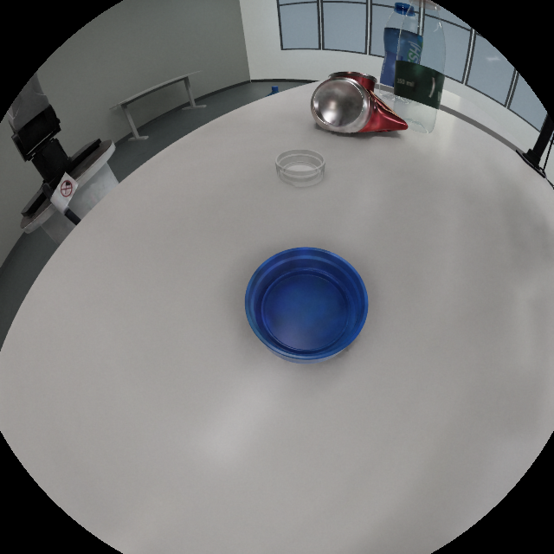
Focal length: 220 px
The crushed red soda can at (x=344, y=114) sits 0.152 m from the camera.
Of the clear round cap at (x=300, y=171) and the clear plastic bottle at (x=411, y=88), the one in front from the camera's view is the clear round cap.
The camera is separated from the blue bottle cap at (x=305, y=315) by 0.078 m.
